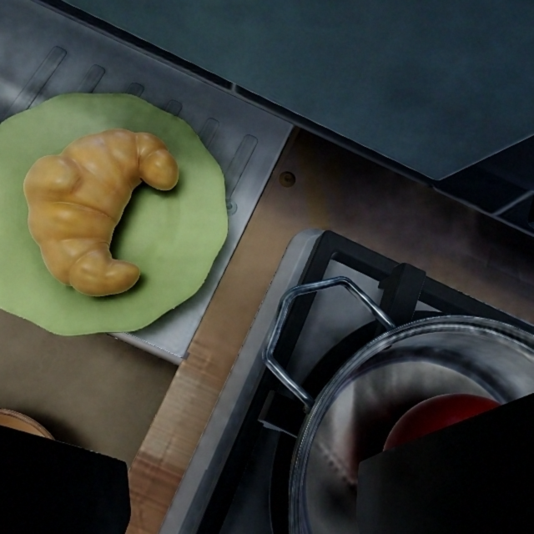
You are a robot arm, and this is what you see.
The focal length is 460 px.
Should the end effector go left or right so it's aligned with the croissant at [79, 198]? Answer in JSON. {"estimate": "left"}
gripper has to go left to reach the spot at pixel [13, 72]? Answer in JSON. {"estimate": true}
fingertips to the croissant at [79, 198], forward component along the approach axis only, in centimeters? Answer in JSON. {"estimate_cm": 8.6}
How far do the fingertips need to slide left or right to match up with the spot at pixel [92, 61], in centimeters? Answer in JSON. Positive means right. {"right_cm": -7.2}
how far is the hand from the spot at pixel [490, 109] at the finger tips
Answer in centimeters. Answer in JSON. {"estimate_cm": 10.1}
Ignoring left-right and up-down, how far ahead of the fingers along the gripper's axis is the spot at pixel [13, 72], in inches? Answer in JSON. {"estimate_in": 5.4}
